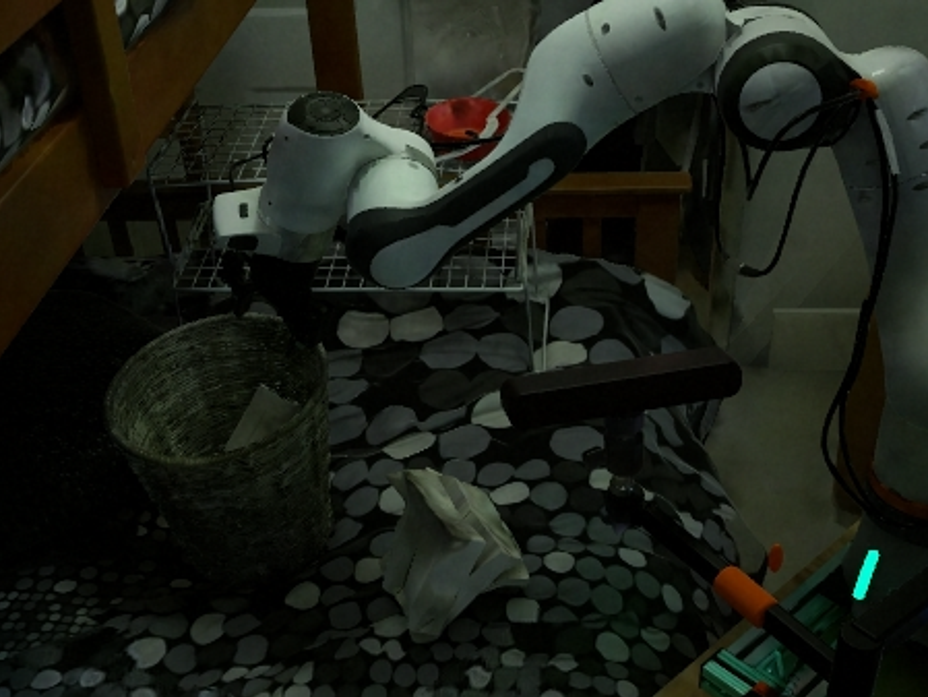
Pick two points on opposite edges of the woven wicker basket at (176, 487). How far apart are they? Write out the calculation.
True size ≈ 25.7 cm
Edges: (121, 450), (328, 450)
Size in the image = 328 − 121 = 207 px
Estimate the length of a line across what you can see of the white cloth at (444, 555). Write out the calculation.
True size ≈ 17.8 cm
Edges: (398, 471), (470, 601)
Size in the image = √((470 − 398)² + (601 − 471)²) = 149 px
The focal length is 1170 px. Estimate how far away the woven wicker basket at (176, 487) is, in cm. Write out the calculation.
Distance from the camera = focal length × true size ÷ size in the image = 1170 × 25.7 ÷ 207 = 145.3 cm
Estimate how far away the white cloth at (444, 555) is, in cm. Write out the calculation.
Distance from the camera = focal length × true size ÷ size in the image = 1170 × 17.8 ÷ 149 = 139.8 cm
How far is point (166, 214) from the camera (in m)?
2.20
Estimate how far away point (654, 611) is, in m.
1.48
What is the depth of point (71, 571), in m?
1.55
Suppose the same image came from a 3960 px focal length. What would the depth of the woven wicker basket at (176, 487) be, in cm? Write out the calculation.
Distance from the camera = focal length × true size ÷ size in the image = 3960 × 25.7 ÷ 207 = 491.7 cm
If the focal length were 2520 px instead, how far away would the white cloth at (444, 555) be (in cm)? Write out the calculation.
Distance from the camera = focal length × true size ÷ size in the image = 2520 × 17.8 ÷ 149 = 301.0 cm
